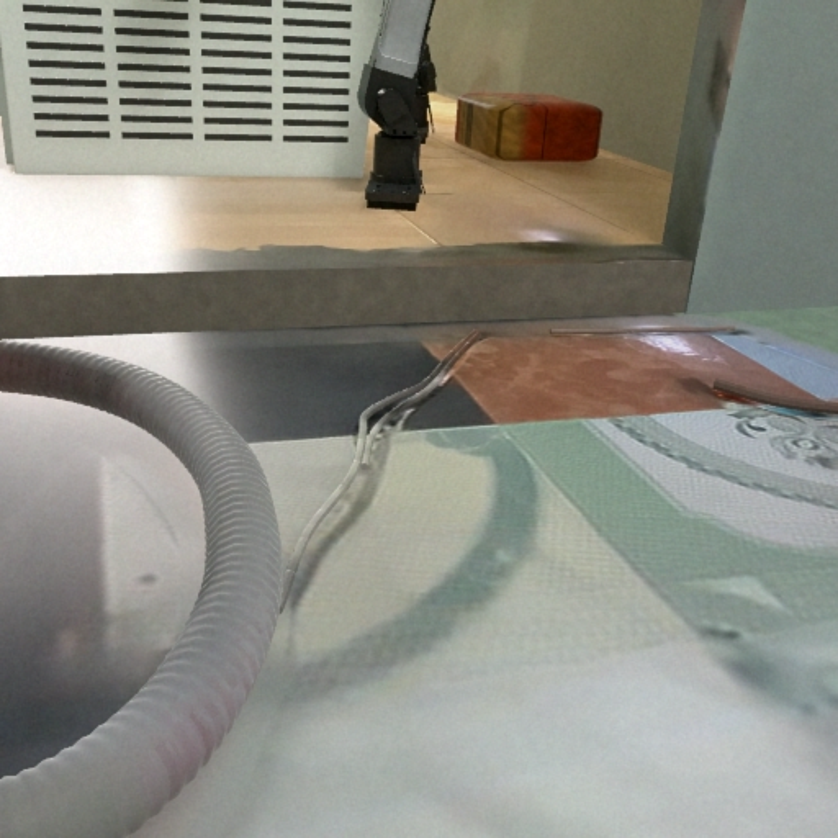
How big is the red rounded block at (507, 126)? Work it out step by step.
Physical size: about 26.3 cm
Edge pixels: (455, 125), (600, 130)
Apparent size = sqrt((600 - 455)^2 + (130 - 125)^2) = 145 px
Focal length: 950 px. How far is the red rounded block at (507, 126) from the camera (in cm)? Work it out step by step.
Distance from the camera = focal length * physical size / apparent size = 950 * 26.3 / 145 = 172.3 cm
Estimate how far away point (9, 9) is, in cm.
120.2
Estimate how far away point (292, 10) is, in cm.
129.3
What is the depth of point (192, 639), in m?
0.426
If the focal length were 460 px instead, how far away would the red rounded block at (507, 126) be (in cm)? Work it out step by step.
Distance from the camera = focal length * physical size / apparent size = 460 * 26.3 / 145 = 83.4 cm
